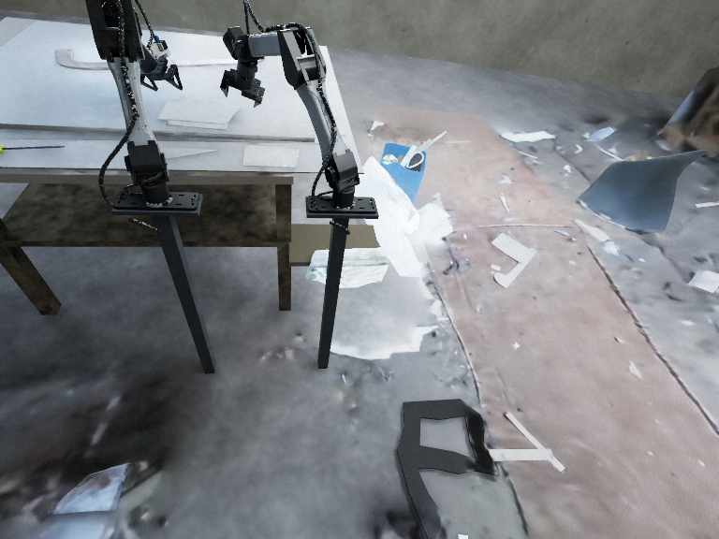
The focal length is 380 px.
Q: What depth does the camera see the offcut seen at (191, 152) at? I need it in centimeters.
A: 120.7
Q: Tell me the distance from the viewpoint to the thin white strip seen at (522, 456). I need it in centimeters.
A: 165.0
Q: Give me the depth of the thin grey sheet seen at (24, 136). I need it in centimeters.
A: 115.0
